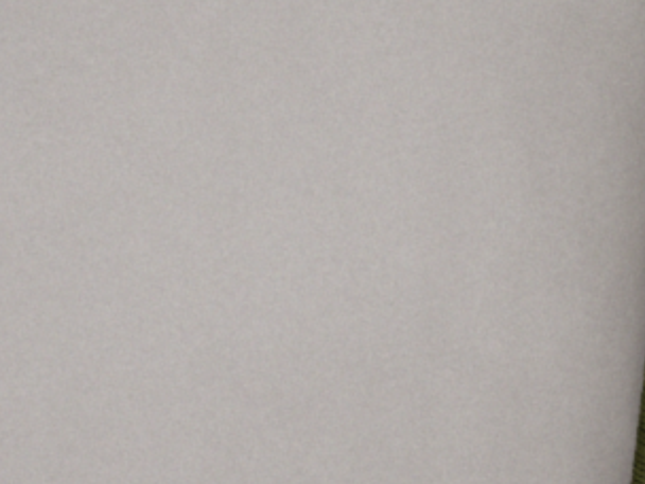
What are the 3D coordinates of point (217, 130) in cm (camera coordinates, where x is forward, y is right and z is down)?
(54.5, -3.4, -3.6)

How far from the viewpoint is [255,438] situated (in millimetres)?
578

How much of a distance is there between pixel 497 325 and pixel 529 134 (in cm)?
6.8

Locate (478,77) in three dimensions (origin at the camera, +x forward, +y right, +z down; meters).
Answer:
(0.553, 0.052, -0.054)

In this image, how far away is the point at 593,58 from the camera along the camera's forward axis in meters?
0.557

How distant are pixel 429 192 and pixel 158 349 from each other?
4.15 inches

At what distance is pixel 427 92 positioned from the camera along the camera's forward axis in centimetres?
55.2

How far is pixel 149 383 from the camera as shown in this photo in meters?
0.567

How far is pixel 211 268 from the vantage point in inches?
21.97

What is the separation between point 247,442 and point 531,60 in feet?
0.534

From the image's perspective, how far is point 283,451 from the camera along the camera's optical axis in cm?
58.1

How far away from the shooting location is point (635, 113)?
0.565 meters

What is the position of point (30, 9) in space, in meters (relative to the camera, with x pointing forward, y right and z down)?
(0.525, -0.090, -0.072)

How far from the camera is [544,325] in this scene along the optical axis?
582 millimetres

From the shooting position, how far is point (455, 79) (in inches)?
21.72
